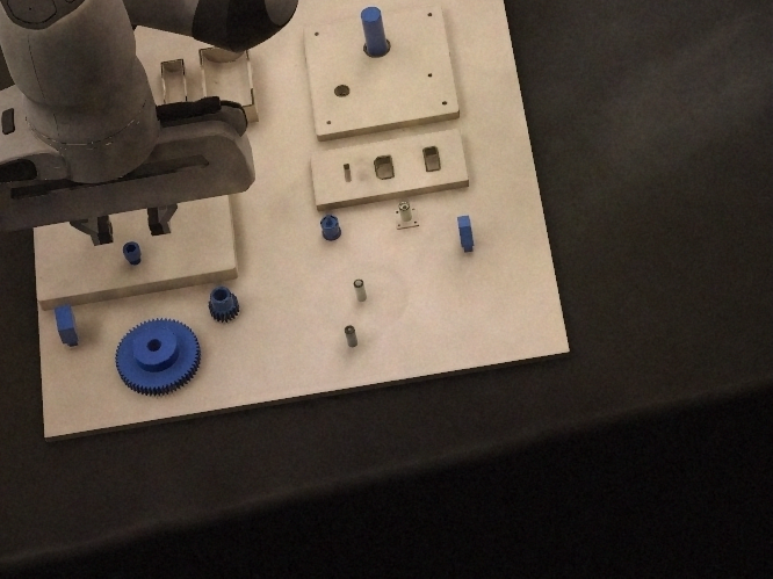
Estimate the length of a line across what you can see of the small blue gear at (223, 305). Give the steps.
True size: about 2.6 cm
Opposite edges: (223, 286), (223, 321)
Apparent size = 321 - 286 = 35 px
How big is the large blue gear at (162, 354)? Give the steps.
True size: about 6.1 cm
Opposite edges: (119, 373), (197, 340)
Apparent size = sqrt((197 - 119)^2 + (373 - 340)^2) = 85 px
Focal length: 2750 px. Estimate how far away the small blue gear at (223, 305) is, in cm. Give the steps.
Depth = focal length * true size / apparent size = 2750 * 2.6 / 35 = 204.3 cm
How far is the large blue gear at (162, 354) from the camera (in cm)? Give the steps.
Depth = focal length * true size / apparent size = 2750 * 6.1 / 85 = 197.4 cm
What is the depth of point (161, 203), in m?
1.984
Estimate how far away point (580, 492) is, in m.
1.990
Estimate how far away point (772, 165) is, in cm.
205.5
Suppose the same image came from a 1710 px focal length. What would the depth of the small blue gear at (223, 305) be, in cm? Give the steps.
Depth = focal length * true size / apparent size = 1710 * 2.6 / 35 = 127.0 cm
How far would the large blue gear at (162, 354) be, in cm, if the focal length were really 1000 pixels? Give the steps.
Depth = focal length * true size / apparent size = 1000 * 6.1 / 85 = 71.8 cm
